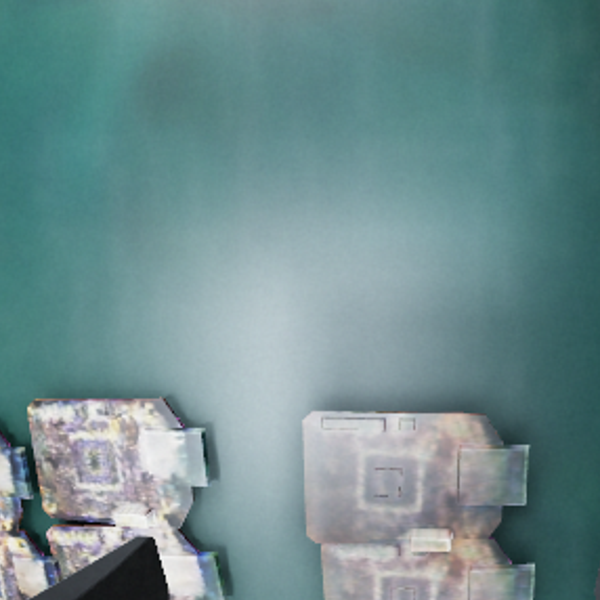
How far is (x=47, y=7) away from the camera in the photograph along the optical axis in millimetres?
193

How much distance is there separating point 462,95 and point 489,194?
1.11 inches

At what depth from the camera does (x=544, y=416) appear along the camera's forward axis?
169 mm

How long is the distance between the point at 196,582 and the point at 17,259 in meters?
0.116

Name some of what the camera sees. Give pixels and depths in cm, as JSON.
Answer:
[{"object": "circuit board", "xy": [349, 470], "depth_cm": 17.7}]

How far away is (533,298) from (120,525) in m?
0.138

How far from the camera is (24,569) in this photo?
0.202 meters

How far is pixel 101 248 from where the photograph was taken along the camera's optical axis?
19.3 cm

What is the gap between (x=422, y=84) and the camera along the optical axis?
0.170m

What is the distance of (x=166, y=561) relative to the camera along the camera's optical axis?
18.9cm

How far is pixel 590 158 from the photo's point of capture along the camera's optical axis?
0.531 ft

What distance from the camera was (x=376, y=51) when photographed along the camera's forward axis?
6.77 inches

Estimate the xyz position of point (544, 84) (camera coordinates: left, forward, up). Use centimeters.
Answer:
(-6.5, 16.3, 5.9)

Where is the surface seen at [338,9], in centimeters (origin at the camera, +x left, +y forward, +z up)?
(-0.9, 17.3, 8.2)
